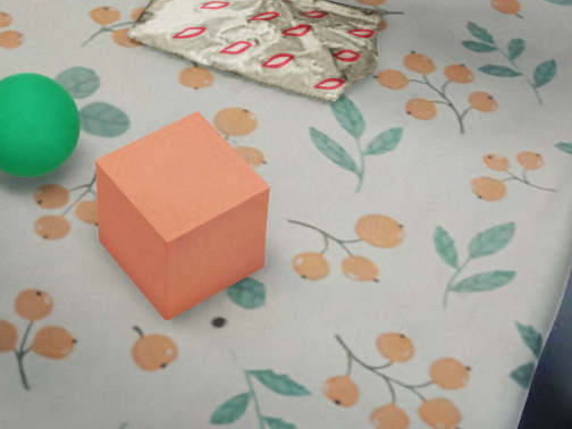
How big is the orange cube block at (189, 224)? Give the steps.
Physical span ≈ 9.6 cm
Edges: (141, 137), (225, 288)
Apparent span = √((225 - 141)² + (288 - 137)²) = 173 px
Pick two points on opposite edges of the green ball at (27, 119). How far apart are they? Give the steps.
Physical span ≈ 6.1 cm
Edges: (27, 72), (27, 176)
Apparent span = 176 - 72 = 104 px
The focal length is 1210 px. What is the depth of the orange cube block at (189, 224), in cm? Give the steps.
Depth = focal length × physical span / apparent span = 1210 × 9.6 / 173 = 67.1 cm
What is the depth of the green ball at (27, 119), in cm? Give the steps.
Depth = focal length × physical span / apparent span = 1210 × 6.1 / 104 = 71.0 cm
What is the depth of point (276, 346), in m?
0.653
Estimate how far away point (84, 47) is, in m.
0.820
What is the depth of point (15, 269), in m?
0.684
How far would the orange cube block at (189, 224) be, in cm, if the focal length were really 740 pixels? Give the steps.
Depth = focal length × physical span / apparent span = 740 × 9.6 / 173 = 41.1 cm
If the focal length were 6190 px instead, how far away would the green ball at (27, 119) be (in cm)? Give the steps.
Depth = focal length × physical span / apparent span = 6190 × 6.1 / 104 = 363.1 cm
